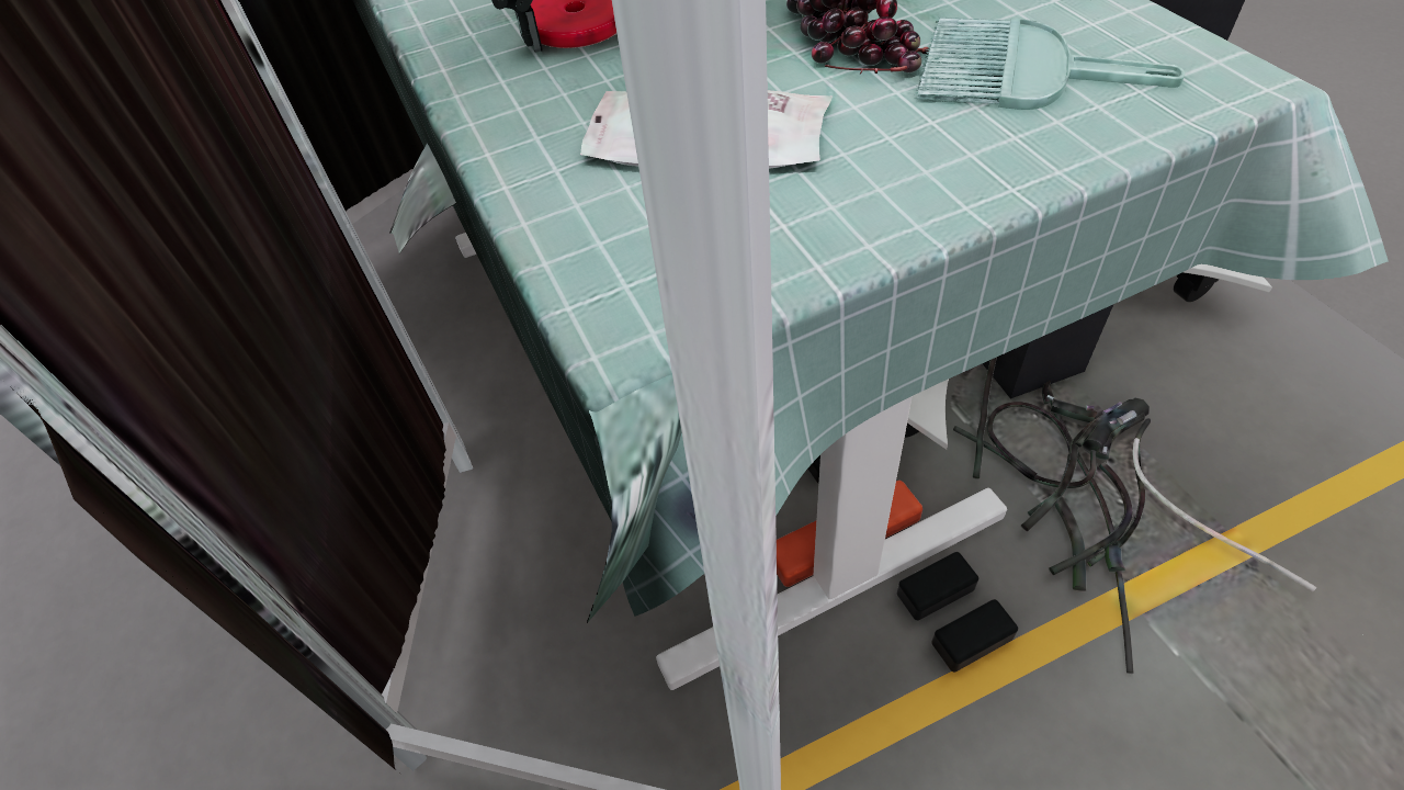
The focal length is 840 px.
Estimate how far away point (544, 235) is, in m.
0.58
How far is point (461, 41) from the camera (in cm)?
76.5
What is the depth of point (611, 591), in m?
0.51
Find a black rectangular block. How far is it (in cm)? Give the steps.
Pixel: (951, 638)
Opposite edges: (939, 654), (1009, 615)
Apparent size = sqrt((1009 - 939)^2 + (654 - 615)^2) = 80 px
Physical size: about 10.4 cm
Distance = focal length * physical size / apparent size = 840 * 10.4 / 80 = 109.2 cm
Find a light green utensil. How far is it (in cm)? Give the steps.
Pixel: (1033, 46)
Opposite edges: (929, 54), (1183, 80)
Apparent size = sqrt((1183 - 929)^2 + (80 - 54)^2) = 255 px
Physical size: about 18.9 cm
Distance = focal length * physical size / apparent size = 840 * 18.9 / 255 = 62.3 cm
